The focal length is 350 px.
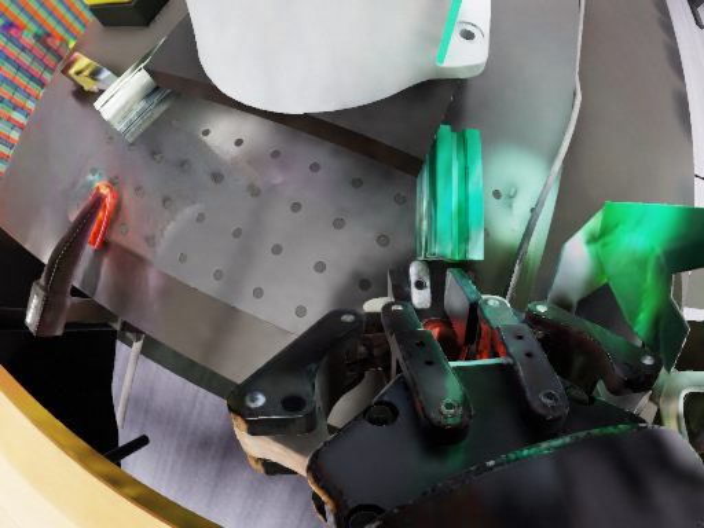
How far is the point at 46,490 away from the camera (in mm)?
161

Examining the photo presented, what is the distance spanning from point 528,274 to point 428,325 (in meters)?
0.068

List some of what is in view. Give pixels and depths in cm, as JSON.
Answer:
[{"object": "small oblong plate", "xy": [418, 267], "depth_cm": 17.9}]

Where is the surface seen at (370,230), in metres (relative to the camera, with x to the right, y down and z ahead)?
(0.010, -0.018, 0.188)

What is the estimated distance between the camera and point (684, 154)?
206 millimetres

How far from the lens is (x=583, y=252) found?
0.192 m

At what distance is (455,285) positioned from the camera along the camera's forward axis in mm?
152

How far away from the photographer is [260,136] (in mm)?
197

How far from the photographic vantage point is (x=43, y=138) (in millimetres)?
220

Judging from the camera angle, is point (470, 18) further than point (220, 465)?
No

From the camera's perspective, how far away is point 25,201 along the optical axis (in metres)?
0.212

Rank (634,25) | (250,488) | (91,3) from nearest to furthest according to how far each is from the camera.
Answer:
(91,3), (634,25), (250,488)

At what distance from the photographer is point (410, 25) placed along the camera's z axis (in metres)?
0.114

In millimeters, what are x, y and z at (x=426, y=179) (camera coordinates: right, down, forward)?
(41, -46, 185)

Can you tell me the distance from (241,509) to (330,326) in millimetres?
1215

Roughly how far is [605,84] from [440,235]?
0.743ft

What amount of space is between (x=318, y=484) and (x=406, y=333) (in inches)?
2.03

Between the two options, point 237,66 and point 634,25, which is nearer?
point 237,66
